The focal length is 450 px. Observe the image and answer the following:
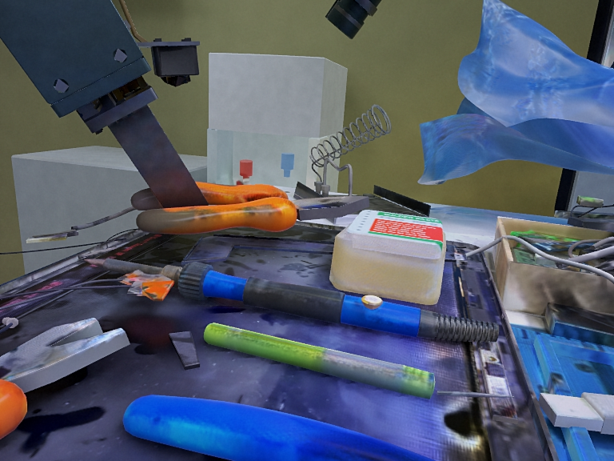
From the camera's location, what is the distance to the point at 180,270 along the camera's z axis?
8.50 inches

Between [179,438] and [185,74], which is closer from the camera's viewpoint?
[179,438]

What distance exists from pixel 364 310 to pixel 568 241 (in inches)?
8.39

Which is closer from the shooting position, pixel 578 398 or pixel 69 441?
pixel 69 441

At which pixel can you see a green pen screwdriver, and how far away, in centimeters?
(348, 368), 16.0 centimeters

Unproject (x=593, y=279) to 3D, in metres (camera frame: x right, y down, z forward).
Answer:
(0.151, 0.026, 0.238)

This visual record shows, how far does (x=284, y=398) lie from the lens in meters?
0.150

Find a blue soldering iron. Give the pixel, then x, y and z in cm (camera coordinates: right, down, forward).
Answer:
(404, 323), at (4.1, 3.9, 19.1)

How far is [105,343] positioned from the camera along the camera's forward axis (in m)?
0.148

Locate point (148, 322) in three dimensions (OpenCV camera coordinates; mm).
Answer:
(-67, 39, 192)

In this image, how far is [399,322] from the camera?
0.191 m

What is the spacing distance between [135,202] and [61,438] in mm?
170

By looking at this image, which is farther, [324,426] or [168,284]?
[168,284]

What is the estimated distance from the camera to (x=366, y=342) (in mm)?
188

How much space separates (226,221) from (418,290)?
114 millimetres

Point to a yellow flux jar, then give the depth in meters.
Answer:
[352, 274], 0.232 meters

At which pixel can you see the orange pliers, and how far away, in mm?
(253, 204), 275 mm

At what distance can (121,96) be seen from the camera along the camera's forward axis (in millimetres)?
231

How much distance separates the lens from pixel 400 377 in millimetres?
155

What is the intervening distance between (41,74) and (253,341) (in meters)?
0.135

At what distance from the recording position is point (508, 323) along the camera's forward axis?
8.34 inches
